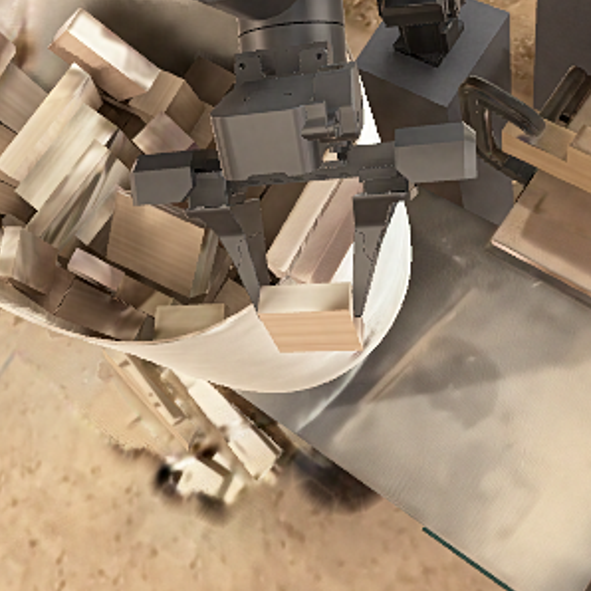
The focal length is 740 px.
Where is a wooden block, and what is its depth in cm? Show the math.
Pixel: (340, 330)
Edge pixels: (261, 319), (354, 316)
Size in the image = √((354 − 261)² + (319 − 316)²) = 93 px
Physical size ≈ 5.3 cm
Depth = focal length × physical size ÷ size in the image = 740 × 5.3 ÷ 93 = 42.2 cm
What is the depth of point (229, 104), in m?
0.348
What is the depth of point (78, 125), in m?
0.691
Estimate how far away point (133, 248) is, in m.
0.669
